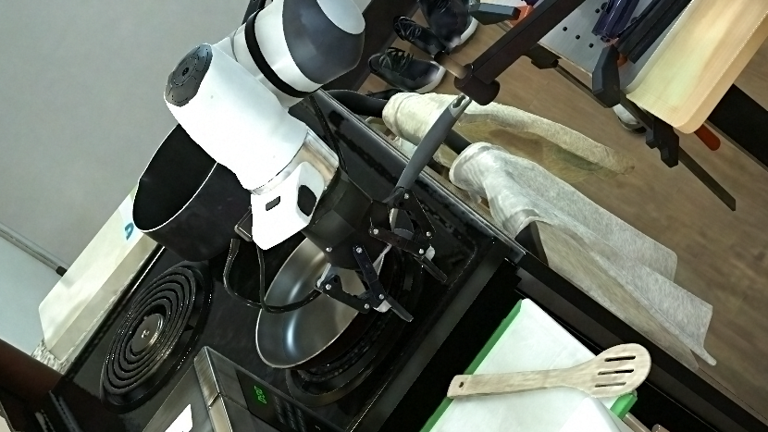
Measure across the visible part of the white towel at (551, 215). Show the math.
Real span: about 35.7 cm
Endpoints: (462, 151), (707, 328)
Span in the image = sqrt((707 - 462)^2 + (328 - 151)^2) = 302 px
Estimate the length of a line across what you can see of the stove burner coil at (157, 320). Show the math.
Real span: about 19.5 cm
Endpoints: (103, 384), (195, 277)
Span in the image = sqrt((195 - 103)^2 + (384 - 277)^2) = 141 px
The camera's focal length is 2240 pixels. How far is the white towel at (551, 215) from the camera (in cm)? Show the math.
Distance = focal length * real span / span in the image = 2240 * 35.7 / 302 = 264.8 cm
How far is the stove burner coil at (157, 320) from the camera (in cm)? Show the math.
Distance = focal length * real span / span in the image = 2240 * 19.5 / 141 = 309.8 cm
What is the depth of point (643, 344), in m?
2.539
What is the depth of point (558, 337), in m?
2.329
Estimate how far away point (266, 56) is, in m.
2.230
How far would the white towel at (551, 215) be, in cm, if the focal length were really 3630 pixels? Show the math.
Distance = focal length * real span / span in the image = 3630 * 35.7 / 302 = 429.1 cm
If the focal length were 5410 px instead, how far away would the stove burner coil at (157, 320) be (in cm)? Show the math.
Distance = focal length * real span / span in the image = 5410 * 19.5 / 141 = 748.2 cm
